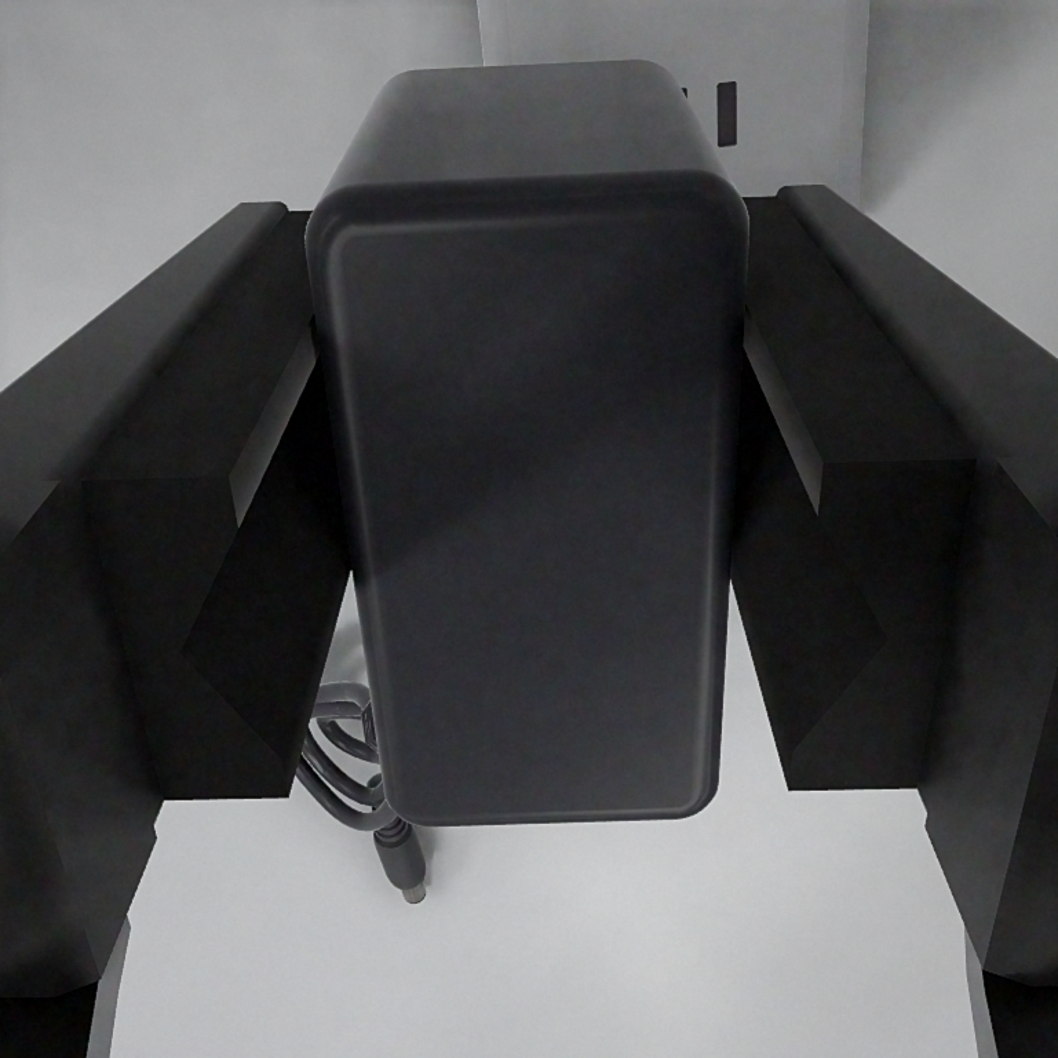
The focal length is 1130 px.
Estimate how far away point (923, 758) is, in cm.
6.5
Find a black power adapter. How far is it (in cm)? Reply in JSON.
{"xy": [515, 473], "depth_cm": 8.0}
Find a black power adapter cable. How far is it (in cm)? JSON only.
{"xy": [390, 839], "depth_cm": 24.1}
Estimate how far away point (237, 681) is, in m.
0.065
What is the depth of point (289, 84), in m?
0.178
